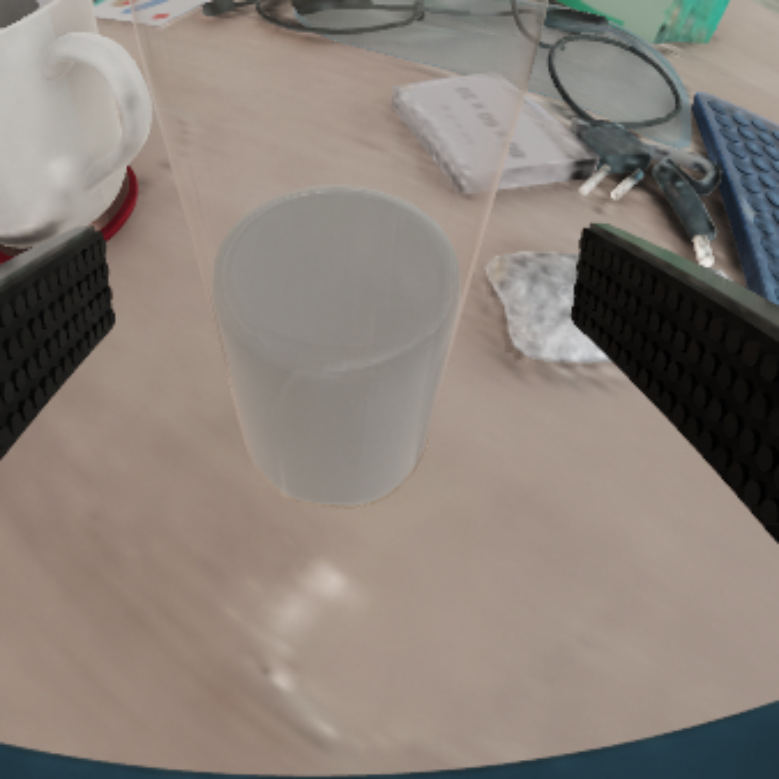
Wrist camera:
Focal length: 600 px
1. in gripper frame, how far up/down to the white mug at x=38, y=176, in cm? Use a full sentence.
In the gripper's frame, the vertical correction needed to align with the white mug at x=38, y=176 is 1.4 centimeters up.
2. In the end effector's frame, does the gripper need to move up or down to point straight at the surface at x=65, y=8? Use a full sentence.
For pointing at the surface at x=65, y=8, the required vertical shift in gripper coordinates is up.
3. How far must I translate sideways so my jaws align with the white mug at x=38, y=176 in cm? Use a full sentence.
With respect to the gripper tips, the lateral displacement of the white mug is 11.6 centimeters left.
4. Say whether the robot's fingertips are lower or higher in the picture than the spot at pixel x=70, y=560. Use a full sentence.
The robot's fingertips are higher in the picture.
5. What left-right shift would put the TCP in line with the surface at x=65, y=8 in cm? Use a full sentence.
Centering the tool tip on the surface at x=65, y=8 calls for a sideways translation of 9.5 centimeters left.
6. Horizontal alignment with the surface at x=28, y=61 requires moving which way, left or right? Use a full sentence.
Relative to the gripper, the surface at x=28, y=61 is on the left.
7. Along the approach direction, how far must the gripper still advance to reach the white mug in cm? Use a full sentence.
The remaining forward travel before the fingers are even with the white mug is 9.2 centimeters.
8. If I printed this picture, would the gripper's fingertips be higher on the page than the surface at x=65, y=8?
No.
